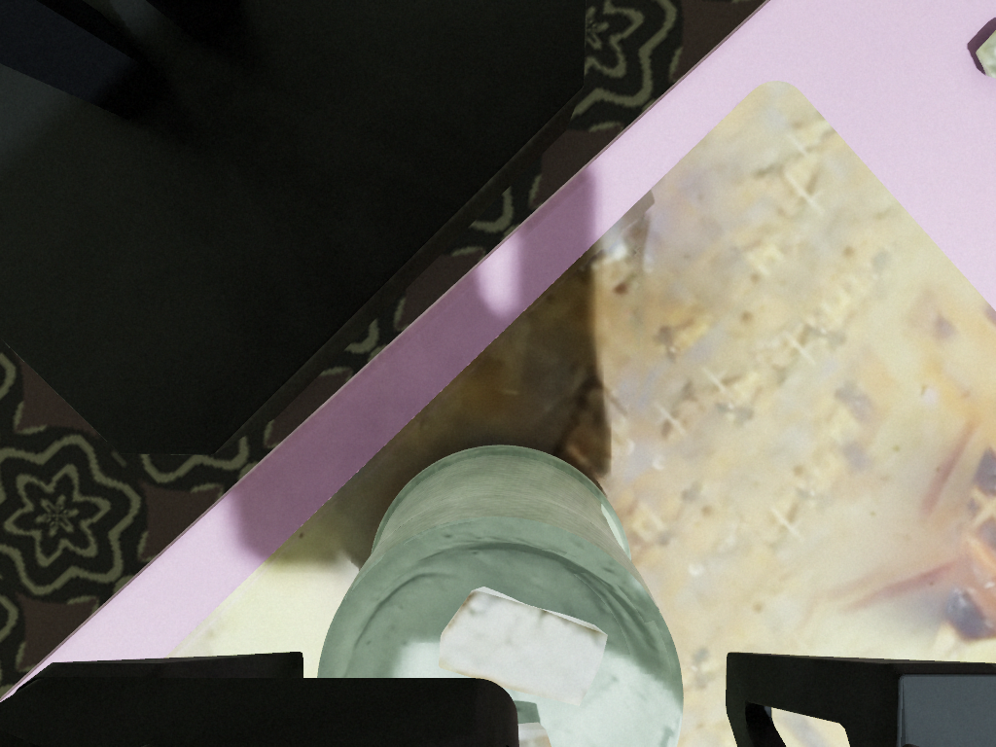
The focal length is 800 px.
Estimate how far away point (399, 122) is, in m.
0.717
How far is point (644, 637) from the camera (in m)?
0.169
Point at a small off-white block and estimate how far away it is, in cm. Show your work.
Pixel: (547, 646)
Edges: (448, 622), (597, 672)
Span in the image = sqrt((597 - 448)^2 + (672 - 622)^2) = 157 px
Actual span: about 3.3 cm
Distance = focal length * actual span / span in the image = 800 * 3.3 / 157 = 16.8 cm
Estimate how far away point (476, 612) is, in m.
0.167
